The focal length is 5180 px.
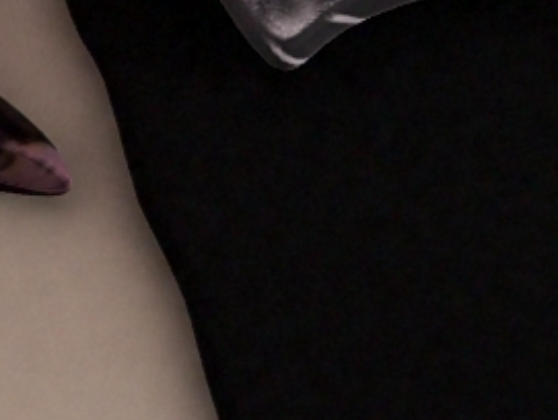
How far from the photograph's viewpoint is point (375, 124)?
53.34 inches

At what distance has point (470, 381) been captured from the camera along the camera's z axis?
129.2 centimetres

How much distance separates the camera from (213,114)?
136.0 centimetres

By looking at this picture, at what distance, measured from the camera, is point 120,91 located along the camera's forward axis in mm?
1367

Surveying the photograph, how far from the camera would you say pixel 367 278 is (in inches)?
51.87

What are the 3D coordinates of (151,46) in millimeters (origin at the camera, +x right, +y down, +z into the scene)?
(-34, -44, 1378)

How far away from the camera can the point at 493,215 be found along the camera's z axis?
1.33m

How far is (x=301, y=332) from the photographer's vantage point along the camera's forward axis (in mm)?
1306

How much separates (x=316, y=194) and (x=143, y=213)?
0.04 m

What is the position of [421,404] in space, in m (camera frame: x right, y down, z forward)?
(0.035, 0.048, 1.288)

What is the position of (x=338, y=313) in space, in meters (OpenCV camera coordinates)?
(0.015, 0.026, 1.310)

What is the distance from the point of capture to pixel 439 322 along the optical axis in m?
1.31

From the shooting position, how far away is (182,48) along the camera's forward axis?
54.21 inches
